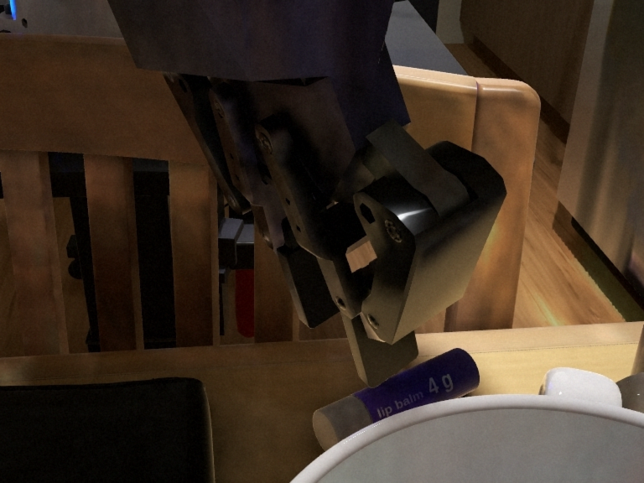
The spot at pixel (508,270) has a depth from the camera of 34.8 centimetres.
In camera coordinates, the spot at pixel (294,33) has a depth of 16.3 centimetres.
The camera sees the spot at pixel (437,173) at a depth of 17.2 centimetres.
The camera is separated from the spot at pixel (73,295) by 171.3 centimetres.
